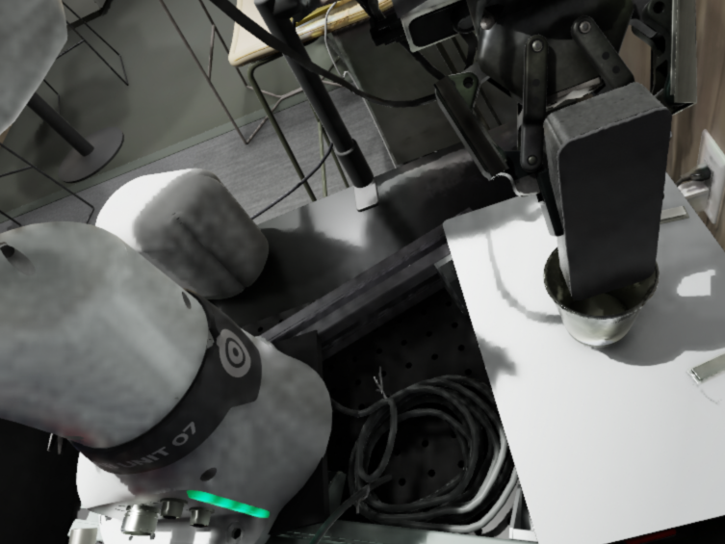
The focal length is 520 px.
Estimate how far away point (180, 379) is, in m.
0.300
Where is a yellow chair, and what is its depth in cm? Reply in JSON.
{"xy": [251, 45], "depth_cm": 93.5}
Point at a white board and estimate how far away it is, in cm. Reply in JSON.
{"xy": [660, 423], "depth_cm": 34.4}
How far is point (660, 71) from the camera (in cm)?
29.4
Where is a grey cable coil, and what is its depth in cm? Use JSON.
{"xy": [379, 417], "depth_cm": 43.4}
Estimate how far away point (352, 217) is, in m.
0.622
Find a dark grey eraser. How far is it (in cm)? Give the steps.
Position in the image: (619, 195)
Edges: (554, 197), (664, 184)
Size in pixels = √((664 − 554)² + (197 − 184)²) = 111 px
Actual size ≈ 5.6 cm
Distance from the camera = focal length × actual size / size in pixels = 520 × 5.6 / 111 = 26.2 cm
